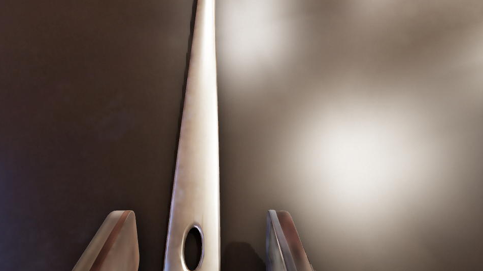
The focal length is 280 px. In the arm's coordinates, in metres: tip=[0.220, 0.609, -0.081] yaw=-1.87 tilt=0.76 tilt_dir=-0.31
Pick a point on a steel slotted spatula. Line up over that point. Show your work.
Steel slotted spatula: at (195, 159)
Spot straight below the gripper: (203, 233)
Error right in the picture ≈ -0.005 m
Error up in the picture ≈ 0.026 m
Picture right, in the arm's axes = (cos(yaw), sin(yaw)) = (cos(-1.87), sin(-1.87)) = (-0.295, -0.956)
Picture up, in the arm's axes = (-sin(yaw), cos(yaw)) = (0.956, -0.295)
Move = error right × picture right + error up × picture up = -0.005 × (-0.295, -0.956) + 0.026 × (0.956, -0.295) = (0.026, -0.003) m
Target = tip + move = (0.220, 0.609) + (0.026, -0.003) = (0.246, 0.606) m
Distance to move = √(0.026² + (-0.003)²) = 0.026 m
Lined up already (within 0.02 m)? 0.026 ≥ 0.02, so no
